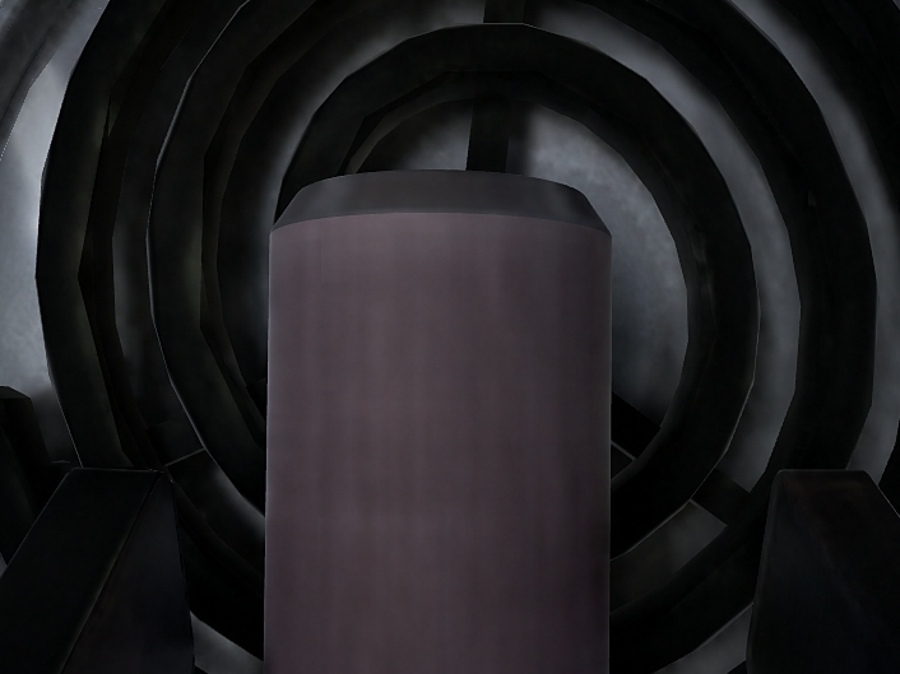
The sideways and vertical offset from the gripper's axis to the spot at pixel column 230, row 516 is 26 millimetres to the left and 13 millimetres down.
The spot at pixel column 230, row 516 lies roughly 35 millimetres from the fingertips.
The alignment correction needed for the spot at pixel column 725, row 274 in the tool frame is 25 millimetres to the right and 15 millimetres up.
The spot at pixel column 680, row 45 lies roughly 53 millimetres from the fingertips.
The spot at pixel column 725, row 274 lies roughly 36 millimetres from the fingertips.
